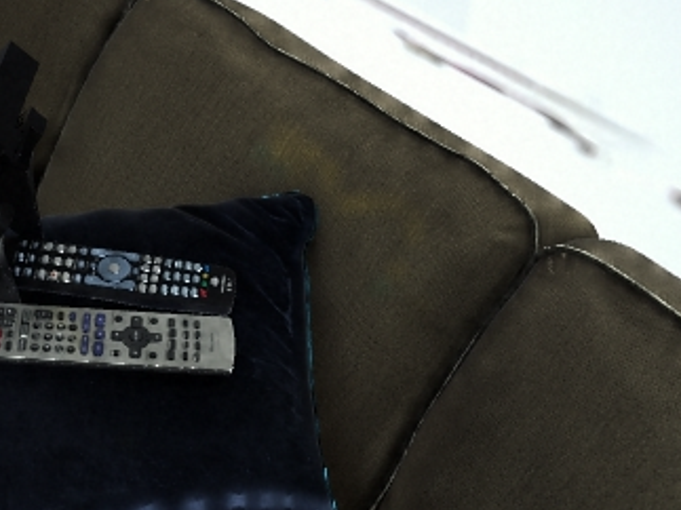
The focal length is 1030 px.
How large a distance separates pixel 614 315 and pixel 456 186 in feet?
0.629

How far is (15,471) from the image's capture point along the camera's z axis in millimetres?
714

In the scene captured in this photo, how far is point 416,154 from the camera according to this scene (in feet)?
3.151

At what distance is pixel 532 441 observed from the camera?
0.817 metres

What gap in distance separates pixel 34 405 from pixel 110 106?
501 mm

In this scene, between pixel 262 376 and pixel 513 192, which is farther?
pixel 513 192

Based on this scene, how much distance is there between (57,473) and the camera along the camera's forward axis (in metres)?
0.719

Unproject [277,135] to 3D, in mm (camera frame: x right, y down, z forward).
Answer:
(-62, -117, 1015)

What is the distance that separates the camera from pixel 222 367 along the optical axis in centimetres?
78.8

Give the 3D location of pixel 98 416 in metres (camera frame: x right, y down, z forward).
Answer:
(-0.177, 0.118, 0.744)

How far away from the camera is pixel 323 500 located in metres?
0.783

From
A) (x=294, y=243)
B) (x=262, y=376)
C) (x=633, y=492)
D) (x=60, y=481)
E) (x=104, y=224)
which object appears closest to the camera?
(x=60, y=481)

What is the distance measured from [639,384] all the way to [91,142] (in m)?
0.670

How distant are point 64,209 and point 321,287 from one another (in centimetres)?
37.1

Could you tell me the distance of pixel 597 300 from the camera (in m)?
0.826

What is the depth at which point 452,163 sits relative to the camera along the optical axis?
94.9 centimetres

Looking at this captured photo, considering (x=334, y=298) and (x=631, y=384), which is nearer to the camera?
(x=631, y=384)
